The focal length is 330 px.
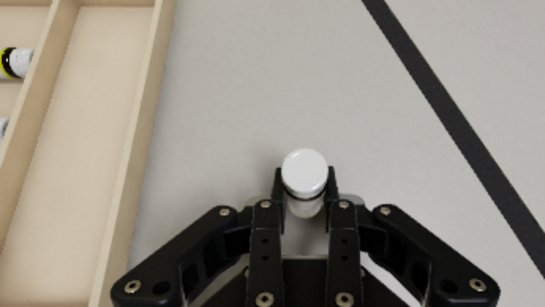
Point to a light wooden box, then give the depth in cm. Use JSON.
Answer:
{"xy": [33, 193], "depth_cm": 25.4}

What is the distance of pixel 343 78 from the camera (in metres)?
0.26

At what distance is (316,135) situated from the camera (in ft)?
0.82

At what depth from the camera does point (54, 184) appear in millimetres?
255

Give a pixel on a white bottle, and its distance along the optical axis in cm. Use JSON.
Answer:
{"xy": [304, 206], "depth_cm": 18.6}

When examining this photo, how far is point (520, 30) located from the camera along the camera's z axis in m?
0.26

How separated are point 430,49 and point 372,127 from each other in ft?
0.29

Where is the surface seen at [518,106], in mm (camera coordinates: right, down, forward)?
(194, -37, 241)

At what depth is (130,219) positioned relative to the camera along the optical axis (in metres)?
0.23

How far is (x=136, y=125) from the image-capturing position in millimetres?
239

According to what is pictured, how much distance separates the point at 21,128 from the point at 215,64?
143 mm

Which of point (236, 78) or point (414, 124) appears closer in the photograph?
point (414, 124)

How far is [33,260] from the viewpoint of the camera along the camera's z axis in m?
0.24

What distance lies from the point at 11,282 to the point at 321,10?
30.1 cm

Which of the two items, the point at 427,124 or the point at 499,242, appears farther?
the point at 427,124

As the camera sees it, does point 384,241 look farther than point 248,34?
No

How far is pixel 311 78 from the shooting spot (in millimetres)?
267

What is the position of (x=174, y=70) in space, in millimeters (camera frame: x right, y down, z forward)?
(-78, -69, 283)

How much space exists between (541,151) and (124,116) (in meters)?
0.32
